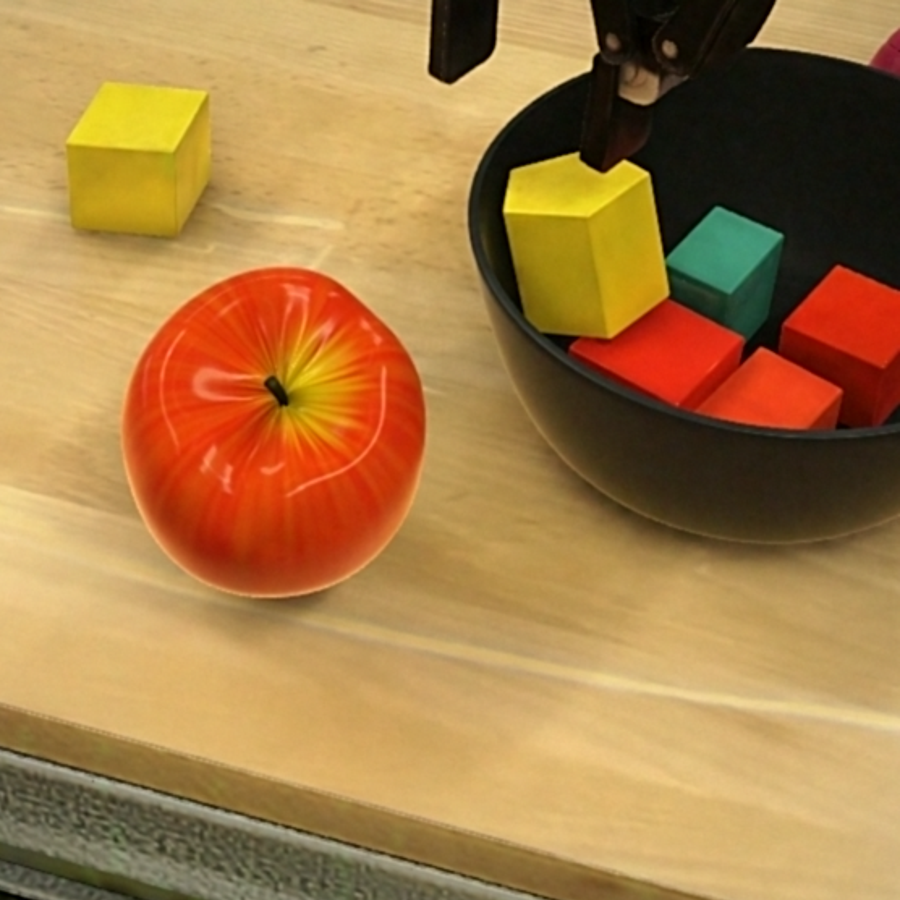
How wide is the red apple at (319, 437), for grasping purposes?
7.9 centimeters
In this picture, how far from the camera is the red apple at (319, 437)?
62.6 centimeters
